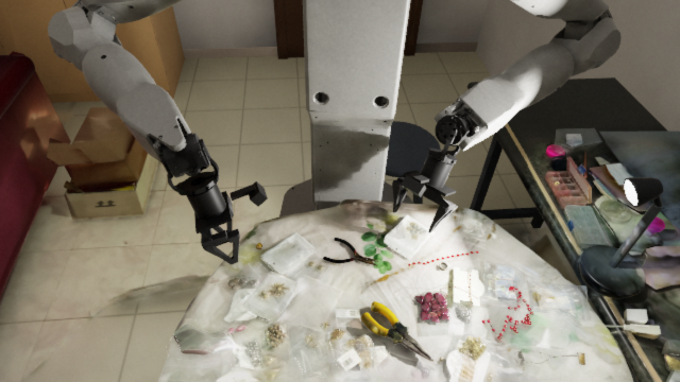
Looking at this photo, is the spot at (x=389, y=55) or the white pouch seen at (x=299, y=246) farther from where the picture was taken? Use a full sentence.
Answer: Depth comparison of the spot at (x=389, y=55) and the white pouch seen at (x=299, y=246): the farther is the white pouch seen at (x=299, y=246).
I want to know how far the spot at (x=600, y=178) is from the camera. No need to be exact. Use a full sentence.
Answer: From the lens, the spot at (x=600, y=178) is about 1.2m away.
How much extra depth does the spot at (x=14, y=83) have over the spot at (x=104, y=83)? No need to be exact. Use a full sentence.
Answer: In this image, the spot at (x=14, y=83) is behind the spot at (x=104, y=83) by roughly 1.1m.
